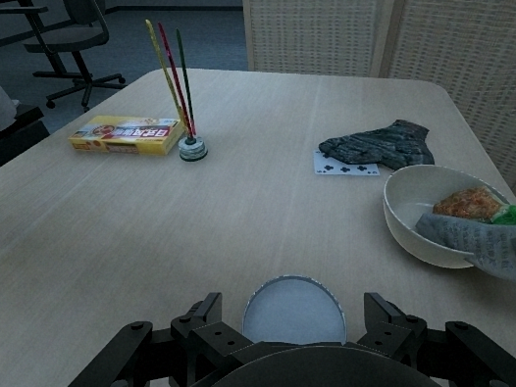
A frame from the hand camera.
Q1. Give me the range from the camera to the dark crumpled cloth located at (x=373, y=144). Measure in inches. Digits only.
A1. 15.7

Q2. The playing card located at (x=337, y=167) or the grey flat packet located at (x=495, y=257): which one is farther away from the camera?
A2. playing card

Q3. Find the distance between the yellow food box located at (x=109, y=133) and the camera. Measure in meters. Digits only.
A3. 0.428

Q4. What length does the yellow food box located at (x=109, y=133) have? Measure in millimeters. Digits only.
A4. 160

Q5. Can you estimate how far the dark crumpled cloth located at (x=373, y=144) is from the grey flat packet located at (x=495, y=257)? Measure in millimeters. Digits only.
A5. 222

